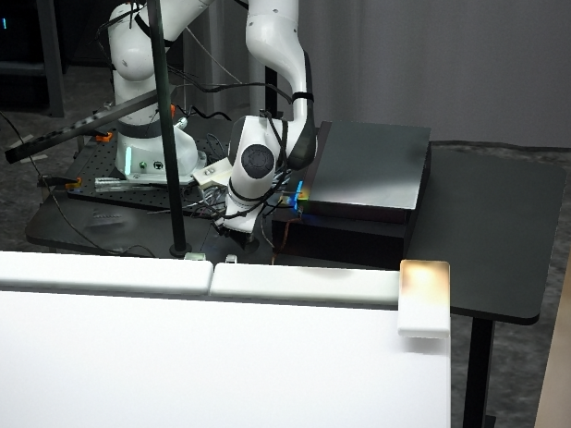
I'm trying to figure out how much farther back pixel (263, 42) is than pixel (289, 412). Any idea in meters? Just the number.
1.22

I'm trying to figure out how much farther back pixel (128, 143) is than pixel (413, 348). Any idea in meters? Just the number.
1.49

I'm trying to figure out how much farther back pixel (541, 318) is than pixel (158, 174). Any idea in meters? Just the number.
1.15

Estimate the distance from the camera to pixel (556, 222). (in meters) Just the number.
3.12

Pixel (289, 412) and pixel (263, 42): distance in meters? Just the number.
1.36

What's the 3D distance pixel (556, 222) to pixel (158, 174) in meters? Just the number.
0.95

